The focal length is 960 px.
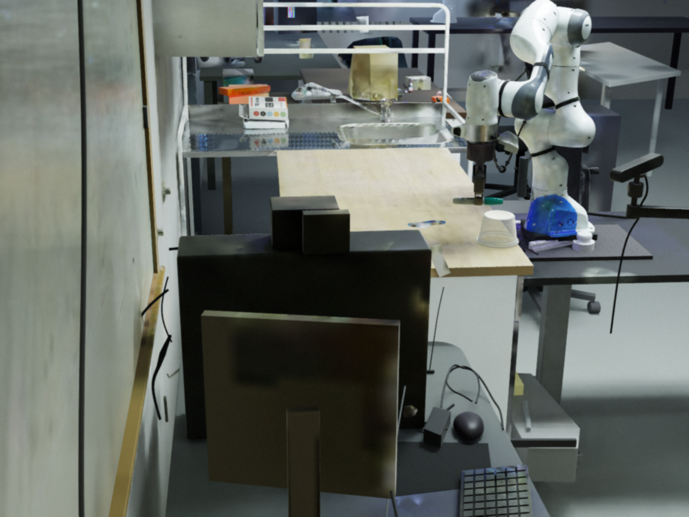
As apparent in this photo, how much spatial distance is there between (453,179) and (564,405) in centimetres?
103.8

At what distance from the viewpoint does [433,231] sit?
108.87 inches

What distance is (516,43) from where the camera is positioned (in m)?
2.704

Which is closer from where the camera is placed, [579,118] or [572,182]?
[579,118]

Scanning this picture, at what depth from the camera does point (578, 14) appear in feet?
9.136

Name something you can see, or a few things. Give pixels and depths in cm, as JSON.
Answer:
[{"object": "plastic cup", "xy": [500, 222], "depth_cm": 262.5}, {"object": "mouse", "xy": [463, 427], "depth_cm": 206.9}, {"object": "dark box", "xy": [315, 228], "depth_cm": 190.7}]

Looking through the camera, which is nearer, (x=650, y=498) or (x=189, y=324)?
(x=189, y=324)

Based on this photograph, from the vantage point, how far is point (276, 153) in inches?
141.04

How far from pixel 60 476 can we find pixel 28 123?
15.51 inches

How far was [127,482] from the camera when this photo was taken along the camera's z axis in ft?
5.022

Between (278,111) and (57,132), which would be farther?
(278,111)

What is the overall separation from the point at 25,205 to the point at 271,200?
3.480 ft

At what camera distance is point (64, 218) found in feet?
3.782

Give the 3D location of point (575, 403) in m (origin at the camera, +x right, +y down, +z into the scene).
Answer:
(0.885, 0.557, 3.696)

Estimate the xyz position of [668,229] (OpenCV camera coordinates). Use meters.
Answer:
(1.107, -0.098, 3.287)

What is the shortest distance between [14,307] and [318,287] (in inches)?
43.87

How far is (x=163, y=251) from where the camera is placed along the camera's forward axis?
2.867 meters

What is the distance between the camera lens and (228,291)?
76.52 inches
